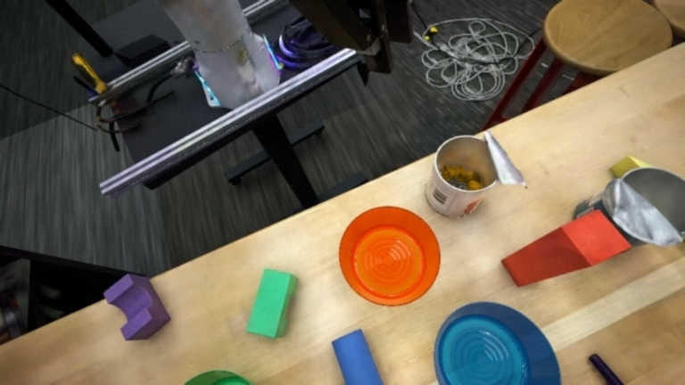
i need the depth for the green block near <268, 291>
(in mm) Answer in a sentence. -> The green block near <268, 291> has a depth from the camera of 372 mm.
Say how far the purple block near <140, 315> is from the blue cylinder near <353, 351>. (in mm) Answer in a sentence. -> The direct distance between the purple block near <140, 315> and the blue cylinder near <353, 351> works out to 267 mm.
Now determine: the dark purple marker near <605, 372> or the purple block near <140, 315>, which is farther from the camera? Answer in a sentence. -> Of the dark purple marker near <605, 372> and the purple block near <140, 315>, the more distant from the viewpoint is the purple block.
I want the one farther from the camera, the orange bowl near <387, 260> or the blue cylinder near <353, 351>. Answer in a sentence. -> Comparing how far the orange bowl near <387, 260> and the blue cylinder near <353, 351> are from the camera, the farther is the orange bowl.
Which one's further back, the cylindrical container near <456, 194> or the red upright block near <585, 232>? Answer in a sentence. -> Depth comparison of the cylindrical container near <456, 194> and the red upright block near <585, 232>: the farther is the cylindrical container.
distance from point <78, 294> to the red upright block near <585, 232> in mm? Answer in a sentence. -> Between point <78, 294> and the red upright block near <585, 232>, the distance is 1825 mm.
